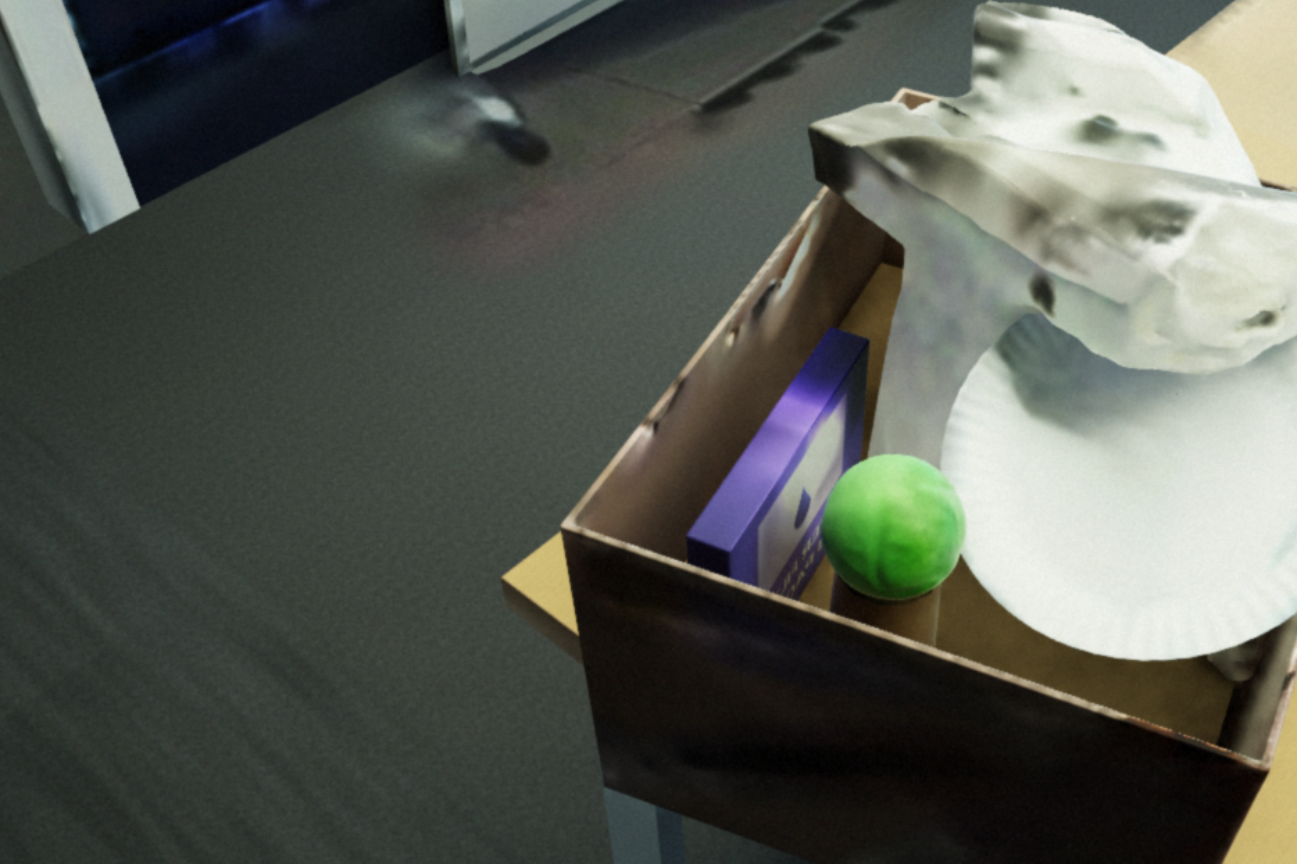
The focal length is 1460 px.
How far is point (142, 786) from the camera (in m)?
1.826
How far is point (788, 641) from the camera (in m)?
0.770
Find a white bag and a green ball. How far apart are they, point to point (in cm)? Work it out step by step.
White bag: pixel (1167, 206), depth ≈ 73.1 cm
Green ball: pixel (888, 545), depth ≈ 75.5 cm
Offset across the image ≈ 21.8 cm
Depth offset = 75.5 - 73.1 = 2.4 cm
Straight-line distance = √(offset across the image² + depth offset²) = √(21.8² + 2.4²) = 21.9 cm
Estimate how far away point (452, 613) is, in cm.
201.1
